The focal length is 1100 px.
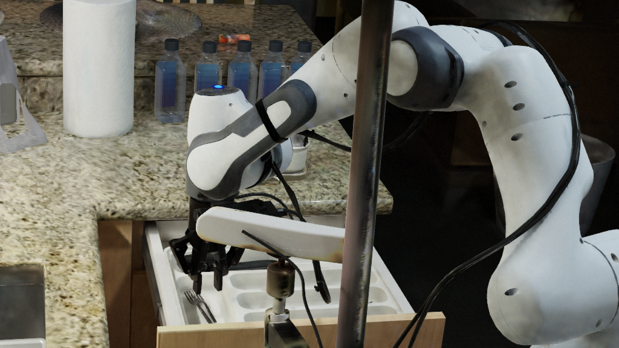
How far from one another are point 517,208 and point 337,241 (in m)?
0.287

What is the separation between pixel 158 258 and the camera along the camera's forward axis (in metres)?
1.943

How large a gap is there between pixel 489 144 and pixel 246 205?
0.526 metres

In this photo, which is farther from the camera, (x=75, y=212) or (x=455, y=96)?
(x=75, y=212)

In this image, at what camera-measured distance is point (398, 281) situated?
3.587 metres

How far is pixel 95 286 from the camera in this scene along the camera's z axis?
1702 millimetres

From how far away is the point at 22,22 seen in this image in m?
2.557

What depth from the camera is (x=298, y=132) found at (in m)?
1.543

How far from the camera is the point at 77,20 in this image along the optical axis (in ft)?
7.087

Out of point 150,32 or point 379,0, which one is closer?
point 379,0

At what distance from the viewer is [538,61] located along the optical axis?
1307mm

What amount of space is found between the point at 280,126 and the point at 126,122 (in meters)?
0.840

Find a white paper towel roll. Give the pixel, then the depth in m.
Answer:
(110,93), 2.224 m

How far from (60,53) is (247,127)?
37.80 inches

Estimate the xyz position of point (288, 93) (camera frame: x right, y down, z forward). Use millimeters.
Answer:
(-29, -110, 1500)

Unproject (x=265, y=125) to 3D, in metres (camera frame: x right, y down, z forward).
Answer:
(-0.061, -0.068, 1.523)

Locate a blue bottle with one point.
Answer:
(172, 98)

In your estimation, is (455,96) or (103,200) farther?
(103,200)

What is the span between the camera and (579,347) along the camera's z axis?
1314 mm
